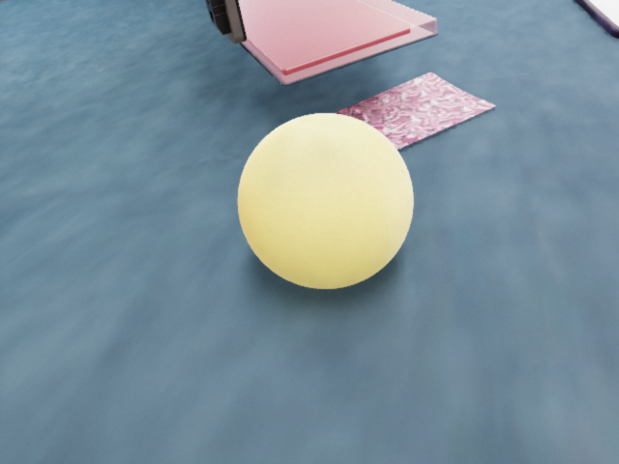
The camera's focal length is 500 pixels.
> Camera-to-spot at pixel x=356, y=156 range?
Roughly 153 mm.
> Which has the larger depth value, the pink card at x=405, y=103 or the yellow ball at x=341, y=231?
The pink card.
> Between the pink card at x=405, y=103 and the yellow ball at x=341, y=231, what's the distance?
Roughly 162 mm.
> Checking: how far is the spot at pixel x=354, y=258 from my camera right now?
Roughly 157 mm.
